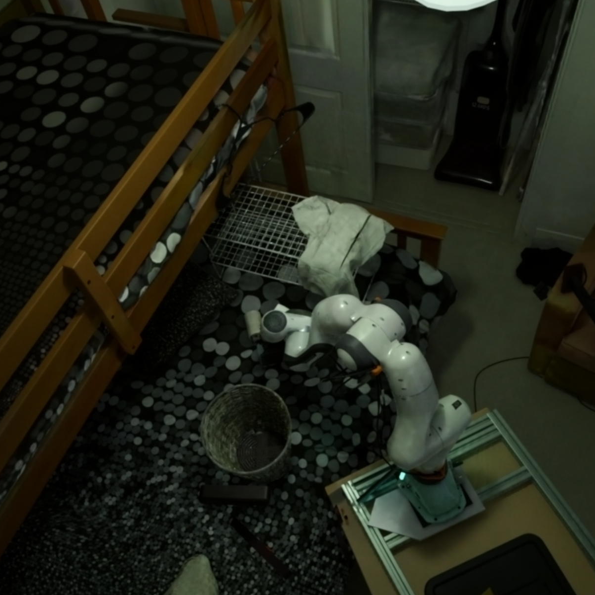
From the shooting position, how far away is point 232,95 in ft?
5.874

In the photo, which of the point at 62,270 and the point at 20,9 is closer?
the point at 62,270

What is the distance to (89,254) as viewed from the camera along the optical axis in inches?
54.29

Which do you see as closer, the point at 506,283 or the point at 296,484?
the point at 296,484

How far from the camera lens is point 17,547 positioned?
1.879 meters

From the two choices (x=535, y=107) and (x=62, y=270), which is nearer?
(x=62, y=270)

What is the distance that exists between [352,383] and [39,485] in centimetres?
112.9

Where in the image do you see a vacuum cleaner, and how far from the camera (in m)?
[453,172], 3.649 m

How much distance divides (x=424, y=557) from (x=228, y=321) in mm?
1086

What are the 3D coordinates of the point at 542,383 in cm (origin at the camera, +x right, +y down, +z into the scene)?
(116.2, 40.8, 294.9)

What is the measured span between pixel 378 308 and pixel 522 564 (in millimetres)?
779

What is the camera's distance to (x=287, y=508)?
1.998m

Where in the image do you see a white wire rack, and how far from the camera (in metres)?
(283, 280), 2.303 metres

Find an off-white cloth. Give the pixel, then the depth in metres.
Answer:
(322, 244), 2.097 metres

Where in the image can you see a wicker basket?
[212,443]

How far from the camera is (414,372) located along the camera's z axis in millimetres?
1498

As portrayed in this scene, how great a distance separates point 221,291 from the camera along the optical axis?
2.422 metres

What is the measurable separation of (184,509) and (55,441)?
69.0 cm

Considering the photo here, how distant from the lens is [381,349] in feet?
4.970

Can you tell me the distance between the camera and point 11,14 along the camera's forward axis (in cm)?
221.0

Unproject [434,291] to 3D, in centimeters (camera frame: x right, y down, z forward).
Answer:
(56.0, -2.3, 254.5)
